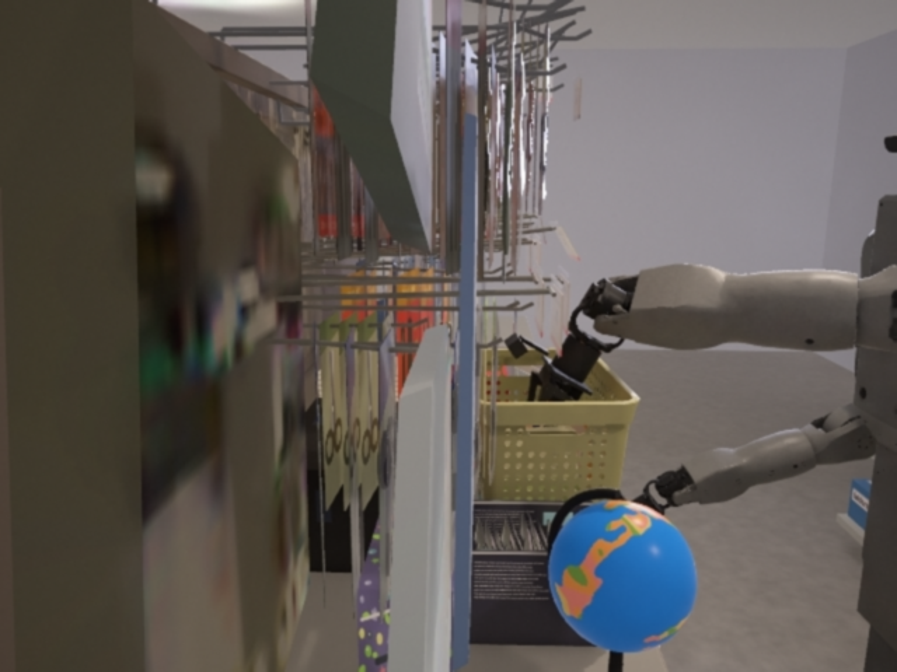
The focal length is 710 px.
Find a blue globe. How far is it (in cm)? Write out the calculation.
Location: (634, 550)
Endpoints: (563, 616), (672, 523)
Size in pixels = √((672 − 563)² + (616 − 523)²) = 143 px
Physical size ≈ 12.6 cm
Depth = focal length × physical size / size in pixels = 710 × 12.6 / 143 = 62.6 cm
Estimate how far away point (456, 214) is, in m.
0.612
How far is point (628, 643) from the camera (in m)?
0.599
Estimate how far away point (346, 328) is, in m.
0.782
